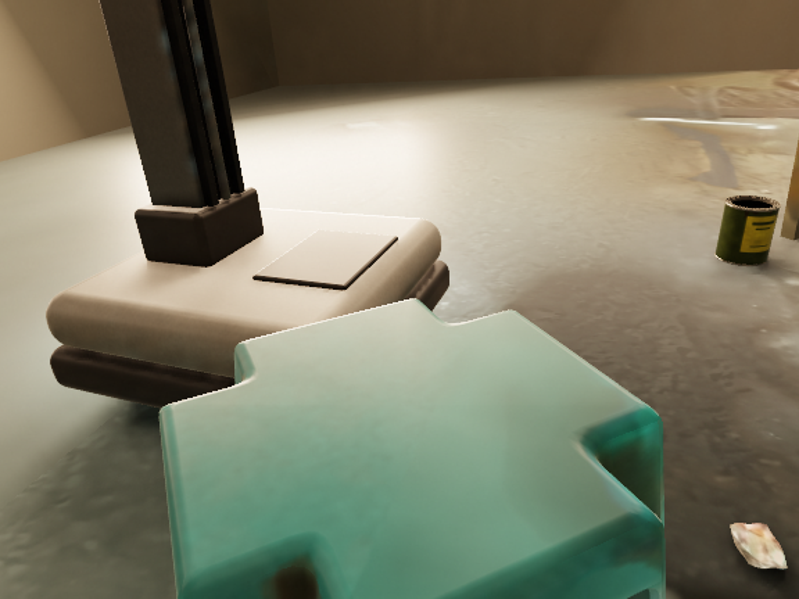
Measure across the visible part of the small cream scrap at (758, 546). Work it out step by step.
Physical span ≈ 5.7 cm
Edge pixels: (742, 522), (773, 568)
Span in pixels = √((773 − 742)² + (568 − 522)²) = 55 px
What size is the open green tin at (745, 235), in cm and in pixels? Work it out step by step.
Physical span ≈ 15.8 cm
Edge pixels: (740, 265), (754, 195)
Span in pixels = √((754 − 740)² + (265 − 195)²) = 71 px
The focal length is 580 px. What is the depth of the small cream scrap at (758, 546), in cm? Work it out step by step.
Distance from the camera = focal length × physical span / span in pixels = 580 × 5.7 / 55 = 60.1 cm
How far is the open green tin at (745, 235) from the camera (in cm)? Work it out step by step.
Distance from the camera = focal length × physical span / span in pixels = 580 × 15.8 / 71 = 129.1 cm
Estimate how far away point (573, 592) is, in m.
0.25
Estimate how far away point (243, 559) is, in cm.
24.9
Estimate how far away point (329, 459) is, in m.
0.30
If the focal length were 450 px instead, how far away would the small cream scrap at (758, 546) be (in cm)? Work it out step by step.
Distance from the camera = focal length × physical span / span in pixels = 450 × 5.7 / 55 = 46.6 cm
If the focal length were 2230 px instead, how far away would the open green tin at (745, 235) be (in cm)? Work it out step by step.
Distance from the camera = focal length × physical span / span in pixels = 2230 × 15.8 / 71 = 496.3 cm
